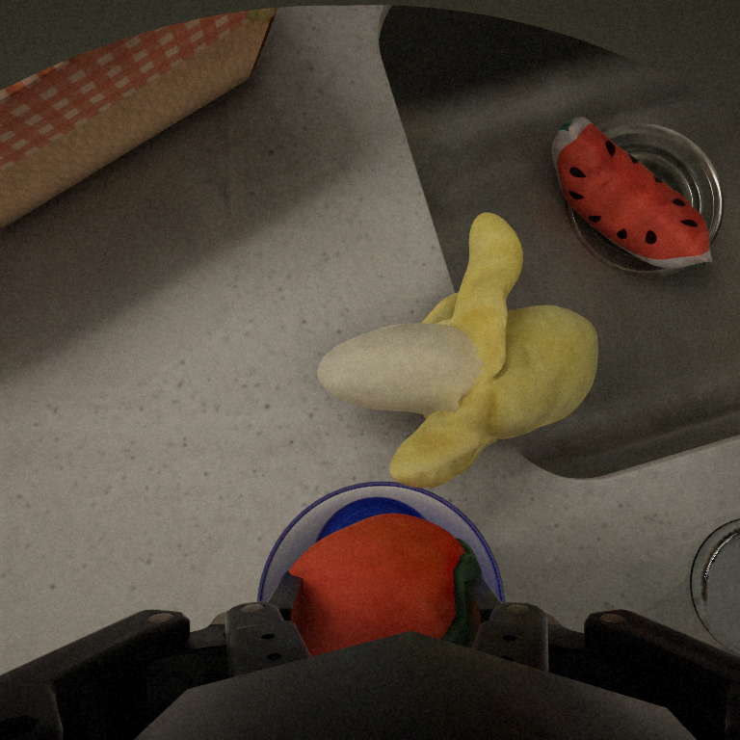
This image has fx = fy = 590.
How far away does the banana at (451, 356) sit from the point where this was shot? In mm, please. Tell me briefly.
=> It's 207 millimetres away.
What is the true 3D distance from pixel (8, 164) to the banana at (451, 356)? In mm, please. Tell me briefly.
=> Roughly 180 millimetres in a straight line.
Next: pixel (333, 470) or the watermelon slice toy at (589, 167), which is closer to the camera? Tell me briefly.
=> pixel (333, 470)
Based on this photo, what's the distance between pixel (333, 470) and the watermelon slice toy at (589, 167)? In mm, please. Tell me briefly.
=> 279 millimetres or so.
